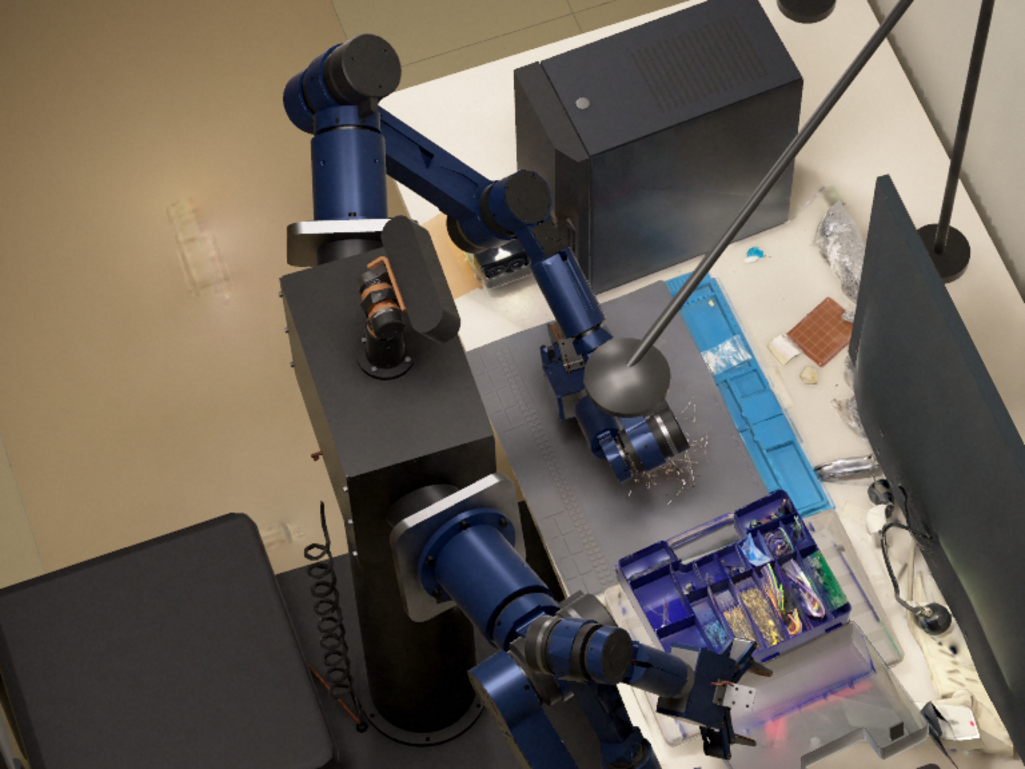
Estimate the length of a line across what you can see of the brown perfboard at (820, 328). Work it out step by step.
Physical size ≈ 7.2 cm
Edge pixels: (807, 313), (840, 350)
Apparent size = √((840 - 807)² + (350 - 313)²) = 50 px
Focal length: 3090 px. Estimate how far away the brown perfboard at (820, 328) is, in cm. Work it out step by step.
Depth = focal length × physical size / apparent size = 3090 × 7.2 / 50 = 445.0 cm
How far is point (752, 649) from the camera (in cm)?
353.2
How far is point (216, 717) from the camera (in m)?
4.393
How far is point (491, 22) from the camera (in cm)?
555.9
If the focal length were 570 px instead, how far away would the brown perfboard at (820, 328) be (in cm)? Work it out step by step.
Depth = focal length × physical size / apparent size = 570 × 7.2 / 50 = 82.1 cm
